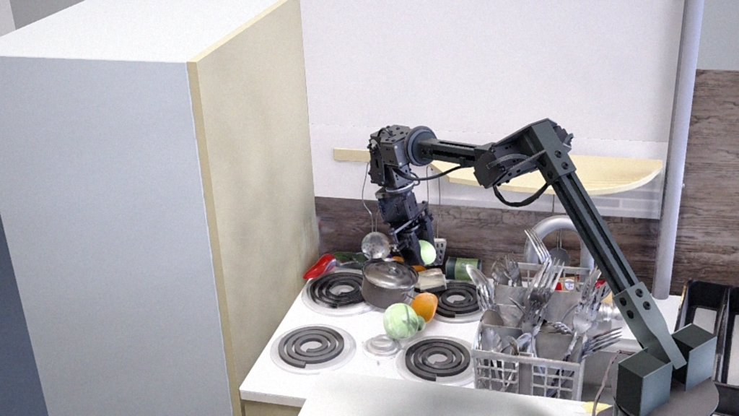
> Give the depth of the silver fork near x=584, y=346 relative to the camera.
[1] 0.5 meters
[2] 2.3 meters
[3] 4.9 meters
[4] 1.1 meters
[4]
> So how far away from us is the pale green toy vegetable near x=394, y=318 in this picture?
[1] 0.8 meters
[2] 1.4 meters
[2]
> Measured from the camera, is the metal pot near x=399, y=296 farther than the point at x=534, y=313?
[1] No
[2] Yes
[2]
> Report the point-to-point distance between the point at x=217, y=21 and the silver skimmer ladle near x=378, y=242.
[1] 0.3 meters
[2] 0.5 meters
[2]
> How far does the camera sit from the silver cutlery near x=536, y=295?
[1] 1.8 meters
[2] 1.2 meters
[2]
